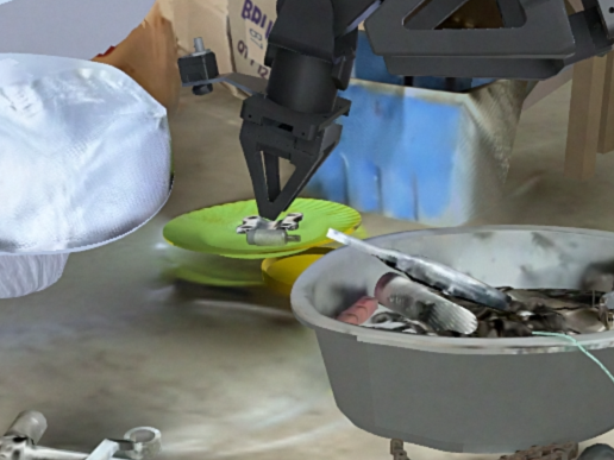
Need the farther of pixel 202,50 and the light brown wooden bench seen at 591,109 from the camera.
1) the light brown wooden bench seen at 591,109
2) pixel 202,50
1

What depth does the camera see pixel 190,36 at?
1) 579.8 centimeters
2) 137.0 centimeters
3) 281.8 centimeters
2

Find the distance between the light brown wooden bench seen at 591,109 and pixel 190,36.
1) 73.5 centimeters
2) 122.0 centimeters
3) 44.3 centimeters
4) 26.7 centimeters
3

